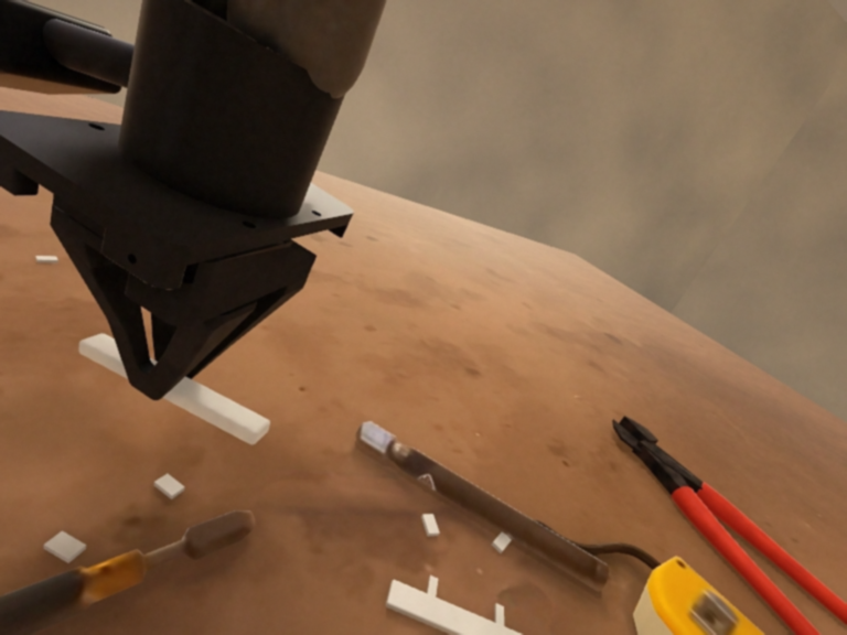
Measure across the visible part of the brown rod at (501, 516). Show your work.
True span ≈ 16.3 cm
Endpoints: (358, 430), (606, 580)
Span in pixels = √((606 - 358)² + (580 - 430)²) = 290 px
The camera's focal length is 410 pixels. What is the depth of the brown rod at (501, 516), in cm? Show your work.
Depth = focal length × true span / span in pixels = 410 × 16.3 / 290 = 23.0 cm
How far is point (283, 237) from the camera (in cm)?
13.7
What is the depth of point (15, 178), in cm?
10.0
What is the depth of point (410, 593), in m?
0.19
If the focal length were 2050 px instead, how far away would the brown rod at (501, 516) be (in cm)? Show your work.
Depth = focal length × true span / span in pixels = 2050 × 16.3 / 290 = 115.2 cm
